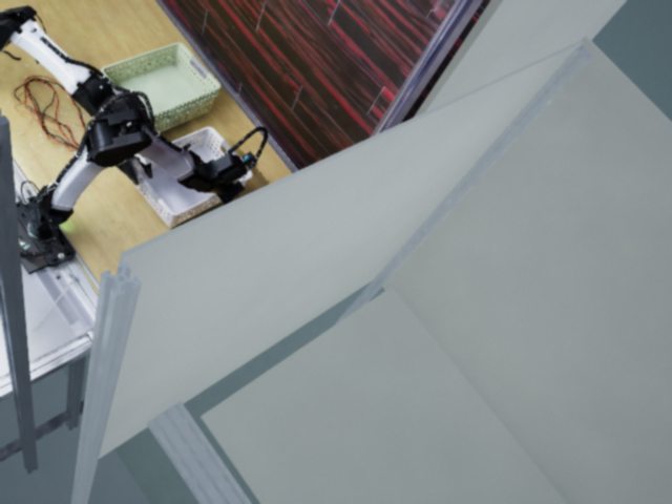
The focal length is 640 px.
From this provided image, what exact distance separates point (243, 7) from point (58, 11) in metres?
0.61

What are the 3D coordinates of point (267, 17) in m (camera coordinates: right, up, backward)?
(-0.198, 0.674, -1.837)

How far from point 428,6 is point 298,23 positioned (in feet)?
1.46

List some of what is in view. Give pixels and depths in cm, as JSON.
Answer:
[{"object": "green basket", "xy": [170, 86], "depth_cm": 198.5}]

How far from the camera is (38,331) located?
150.3 cm

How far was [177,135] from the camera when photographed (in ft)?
6.37

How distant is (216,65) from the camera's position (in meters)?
2.16

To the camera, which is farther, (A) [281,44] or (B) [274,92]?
(B) [274,92]

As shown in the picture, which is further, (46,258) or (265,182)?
(265,182)

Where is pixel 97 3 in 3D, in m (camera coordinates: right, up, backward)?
(-0.780, 0.811, -2.087)

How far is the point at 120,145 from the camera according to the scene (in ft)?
4.46

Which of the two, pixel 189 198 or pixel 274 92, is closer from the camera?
pixel 189 198

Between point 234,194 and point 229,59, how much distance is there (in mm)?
585

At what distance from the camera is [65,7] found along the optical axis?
2.03m

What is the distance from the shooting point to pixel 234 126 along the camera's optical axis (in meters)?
2.04

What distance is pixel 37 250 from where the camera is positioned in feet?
5.21

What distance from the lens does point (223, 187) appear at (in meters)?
1.69

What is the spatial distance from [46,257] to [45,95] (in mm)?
552
